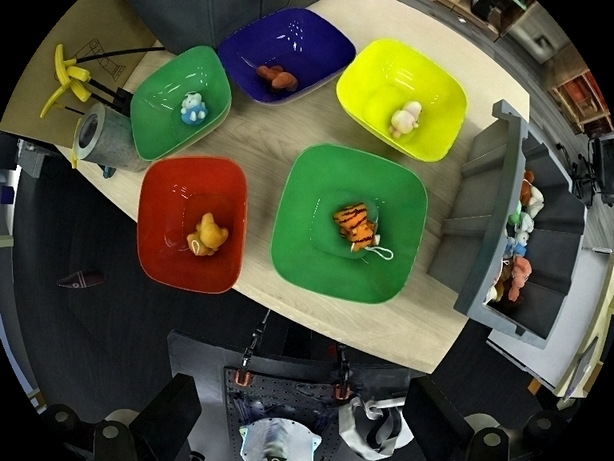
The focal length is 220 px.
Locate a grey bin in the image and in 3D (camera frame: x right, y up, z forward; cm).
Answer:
(555, 233), at (49.7, -0.6, 24.8)

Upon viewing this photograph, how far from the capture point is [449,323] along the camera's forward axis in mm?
367

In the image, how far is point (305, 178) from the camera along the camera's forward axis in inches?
12.72

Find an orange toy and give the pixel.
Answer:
(352,219)

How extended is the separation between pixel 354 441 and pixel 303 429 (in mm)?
125

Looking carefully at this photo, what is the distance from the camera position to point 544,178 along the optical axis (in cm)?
28.3

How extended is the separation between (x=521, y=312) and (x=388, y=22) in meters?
0.69

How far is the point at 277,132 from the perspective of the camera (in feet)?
1.19

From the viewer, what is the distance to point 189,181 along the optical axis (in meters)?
0.35

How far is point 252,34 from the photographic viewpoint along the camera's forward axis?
0.29m

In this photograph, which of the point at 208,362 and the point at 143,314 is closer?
the point at 208,362

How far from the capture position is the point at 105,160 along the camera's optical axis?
0.27m

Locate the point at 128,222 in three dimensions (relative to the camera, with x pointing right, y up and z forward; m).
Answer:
(-1.325, 0.056, 1.294)

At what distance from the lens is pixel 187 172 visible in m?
0.33

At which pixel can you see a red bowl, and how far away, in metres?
[185, 187], 0.356 metres

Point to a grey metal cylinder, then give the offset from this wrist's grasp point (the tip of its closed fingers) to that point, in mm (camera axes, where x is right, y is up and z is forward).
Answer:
(114, 134), offset (-315, 226, 168)

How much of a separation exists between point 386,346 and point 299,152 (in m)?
0.39

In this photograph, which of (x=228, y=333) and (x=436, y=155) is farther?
(x=228, y=333)

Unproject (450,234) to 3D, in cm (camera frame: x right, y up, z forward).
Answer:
(24.6, -0.6, 33.0)

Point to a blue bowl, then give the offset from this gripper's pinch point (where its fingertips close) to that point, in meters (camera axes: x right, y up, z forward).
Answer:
(309, 50), offset (0.008, 0.419, 0.257)

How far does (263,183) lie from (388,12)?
1.759 ft

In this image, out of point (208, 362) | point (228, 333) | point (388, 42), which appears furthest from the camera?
point (228, 333)

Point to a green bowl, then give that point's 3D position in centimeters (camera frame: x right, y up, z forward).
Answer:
(161, 136), at (-28.1, 18.2, 34.5)
